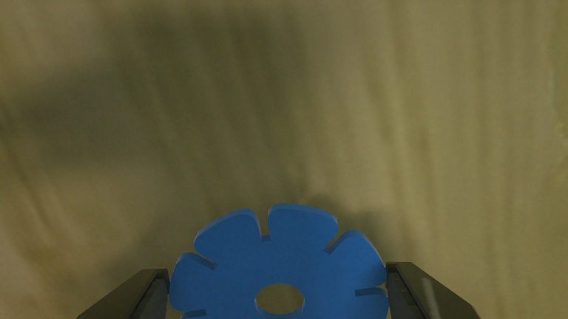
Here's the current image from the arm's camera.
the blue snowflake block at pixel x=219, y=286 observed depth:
89 millimetres
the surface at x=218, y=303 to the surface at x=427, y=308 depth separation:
22 millimetres
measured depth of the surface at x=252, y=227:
83 millimetres
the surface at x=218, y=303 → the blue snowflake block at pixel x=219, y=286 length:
4 millimetres
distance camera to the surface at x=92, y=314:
70 millimetres
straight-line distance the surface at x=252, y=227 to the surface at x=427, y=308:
31 millimetres
